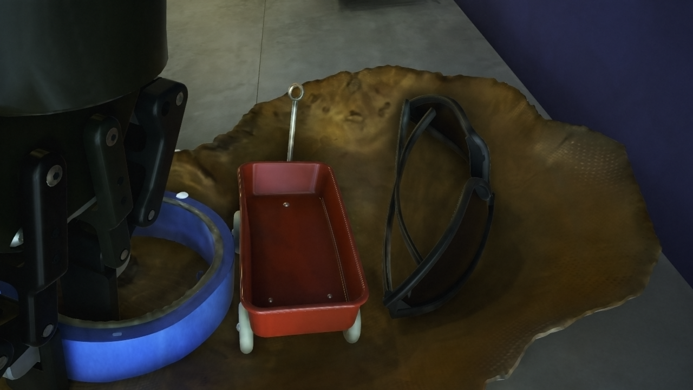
What width must the gripper clear to close on the black curved eyewear at <437, 277>?
A: 52 mm
B: 11 mm
C: 24 mm
D: 113 mm
Answer: A: 52 mm
From the blue masking tape at <133, 340>, how far is the black curved eyewear at <437, 277>?
A: 67 mm
B: 124 mm
Answer: B: 124 mm
Which sits further from the lens, the blue masking tape at <133, 340> or the black curved eyewear at <437, 277>?
A: the blue masking tape
B: the black curved eyewear
Answer: B: the black curved eyewear
